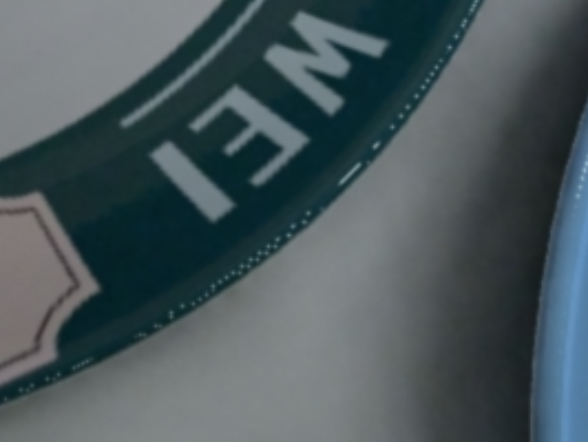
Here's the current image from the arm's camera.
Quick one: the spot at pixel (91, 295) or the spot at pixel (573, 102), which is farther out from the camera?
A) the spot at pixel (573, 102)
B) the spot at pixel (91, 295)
A)
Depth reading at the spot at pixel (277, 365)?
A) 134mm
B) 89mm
A)
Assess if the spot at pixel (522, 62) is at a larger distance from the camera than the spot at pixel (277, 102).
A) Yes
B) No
A)
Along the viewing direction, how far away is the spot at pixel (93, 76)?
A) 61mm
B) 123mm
B)
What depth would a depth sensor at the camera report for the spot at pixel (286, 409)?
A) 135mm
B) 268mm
A)
